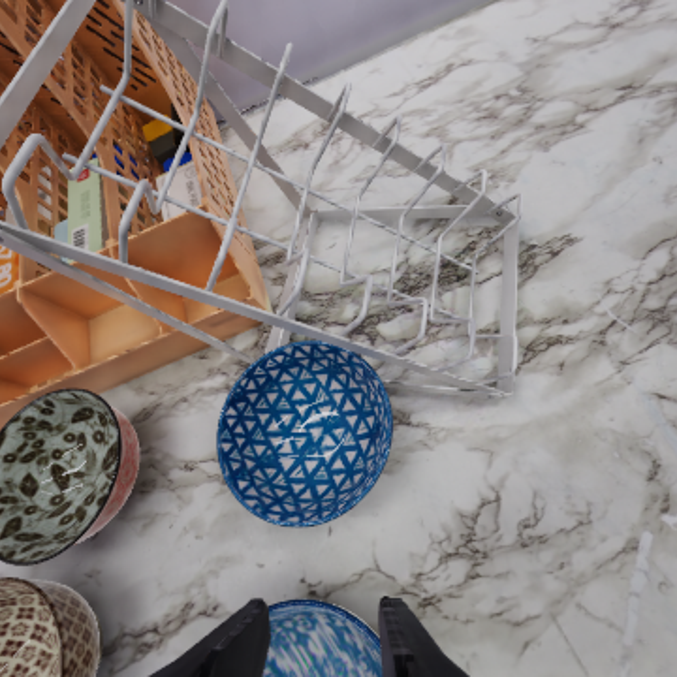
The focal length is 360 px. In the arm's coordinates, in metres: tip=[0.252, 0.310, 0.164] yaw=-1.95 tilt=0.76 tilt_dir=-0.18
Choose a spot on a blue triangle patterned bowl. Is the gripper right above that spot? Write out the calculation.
Blue triangle patterned bowl: at (331, 407)
Going straight down, the gripper lands at: (391, 523)
Offset right in the picture ≈ -0.042 m
Offset up in the picture ≈ 0.080 m
Picture right, in the arm's axes = (cos(yaw), sin(yaw)) = (cos(-1.95), sin(-1.95)) = (-0.370, -0.929)
Picture up, in the arm's axes = (-sin(yaw), cos(yaw)) = (0.929, -0.370)
Move = offset right × picture right + offset up × picture up = -0.042 × (-0.370, -0.929) + 0.080 × (0.929, -0.370) = (0.090, 0.009) m
Target = tip + move = (0.252, 0.310) + (0.090, 0.009) = (0.342, 0.319) m
Length of the move = √(0.090² + 0.009²) = 0.090 m
Lined up (within 0.02 m)? 0.090 ≥ 0.02, so no
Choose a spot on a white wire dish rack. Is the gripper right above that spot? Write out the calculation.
White wire dish rack: at (44, 55)
Going straight down, the gripper lands at: (391, 523)
Offset right in the picture ≈ -0.131 m
Offset up in the picture ≈ 0.212 m
Picture right, in the arm's axes = (cos(yaw), sin(yaw)) = (cos(-1.95), sin(-1.95)) = (-0.370, -0.929)
Picture up, in the arm's axes = (-sin(yaw), cos(yaw)) = (0.929, -0.370)
Move = offset right × picture right + offset up × picture up = -0.131 × (-0.370, -0.929) + 0.212 × (0.929, -0.370) = (0.245, 0.043) m
Target = tip + move = (0.252, 0.310) + (0.245, 0.043) = (0.497, 0.353) m
Length of the move = √(0.245² + 0.043²) = 0.249 m
Lined up (within 0.02 m)? 0.249 ≥ 0.02, so no
